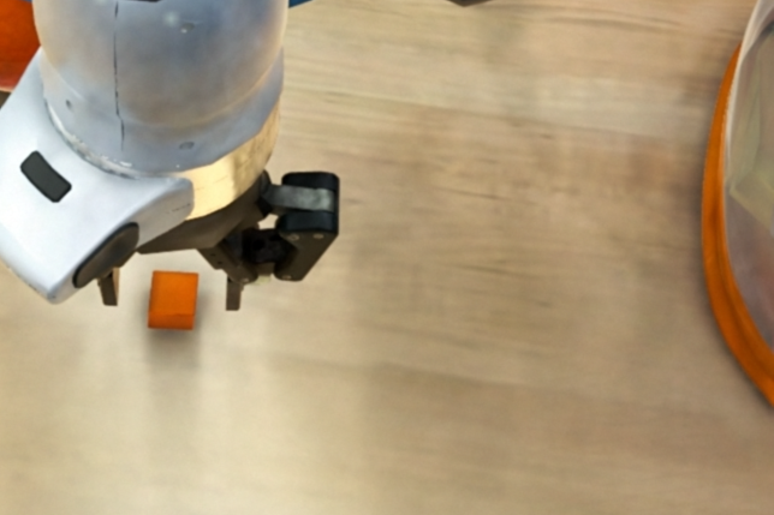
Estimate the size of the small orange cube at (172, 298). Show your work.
Actual size ≈ 2.6 cm
Edges: (170, 328), (174, 271)
Size in the image = √((174 − 170)² + (328 − 271)²) = 57 px
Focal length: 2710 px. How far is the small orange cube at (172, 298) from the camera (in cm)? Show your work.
Distance from the camera = focal length × actual size / size in the image = 2710 × 2.6 / 57 = 123.6 cm
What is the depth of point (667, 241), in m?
1.233
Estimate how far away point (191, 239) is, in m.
1.043
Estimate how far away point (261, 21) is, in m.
0.892
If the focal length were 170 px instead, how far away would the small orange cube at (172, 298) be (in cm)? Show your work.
Distance from the camera = focal length × actual size / size in the image = 170 × 2.6 / 57 = 7.8 cm
